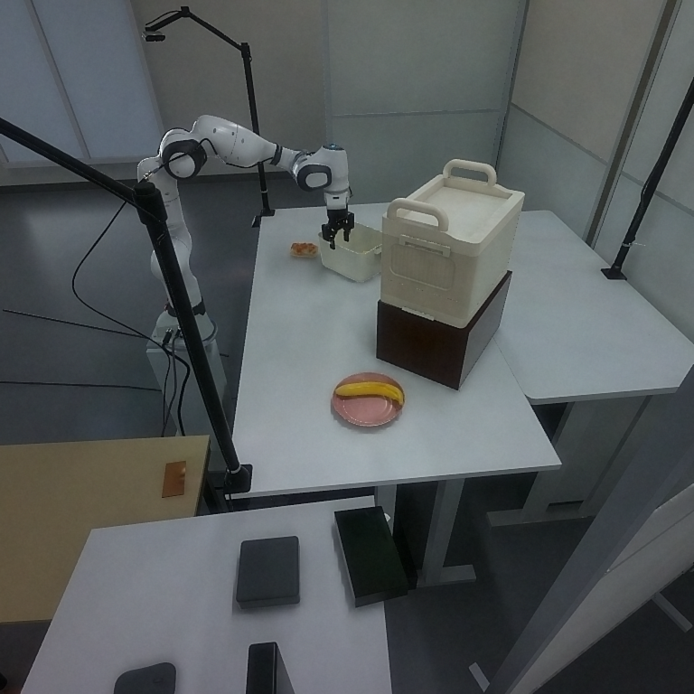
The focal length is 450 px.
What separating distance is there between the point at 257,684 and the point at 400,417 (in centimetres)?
80.9

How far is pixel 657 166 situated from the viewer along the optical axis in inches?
57.55

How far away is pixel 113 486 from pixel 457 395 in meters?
0.929

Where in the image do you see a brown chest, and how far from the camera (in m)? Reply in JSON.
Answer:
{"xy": [461, 347], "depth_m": 1.178}

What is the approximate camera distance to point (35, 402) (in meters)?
2.327

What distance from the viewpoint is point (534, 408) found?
222.0 cm

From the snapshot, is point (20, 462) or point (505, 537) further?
point (505, 537)

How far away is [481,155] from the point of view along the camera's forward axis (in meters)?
2.660

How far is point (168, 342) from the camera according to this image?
160.4cm

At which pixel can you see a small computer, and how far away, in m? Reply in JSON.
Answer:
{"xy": [259, 566], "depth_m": 0.898}

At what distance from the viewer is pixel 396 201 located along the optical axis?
1.051m

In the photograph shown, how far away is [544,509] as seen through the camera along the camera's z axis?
5.543 ft

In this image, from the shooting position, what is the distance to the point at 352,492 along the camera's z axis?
1775mm

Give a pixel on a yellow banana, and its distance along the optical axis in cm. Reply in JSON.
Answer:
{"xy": [376, 389], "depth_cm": 124.0}

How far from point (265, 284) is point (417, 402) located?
2.645 feet

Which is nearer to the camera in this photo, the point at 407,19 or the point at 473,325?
the point at 473,325

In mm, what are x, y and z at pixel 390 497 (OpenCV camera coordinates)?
(117, 401, 1202)

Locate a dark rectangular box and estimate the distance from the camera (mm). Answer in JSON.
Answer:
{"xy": [379, 549], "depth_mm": 918}

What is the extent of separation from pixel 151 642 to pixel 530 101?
8.601 ft

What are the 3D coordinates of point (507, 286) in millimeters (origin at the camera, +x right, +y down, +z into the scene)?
(488, -183, 1373)

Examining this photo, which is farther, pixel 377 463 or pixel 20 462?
pixel 20 462
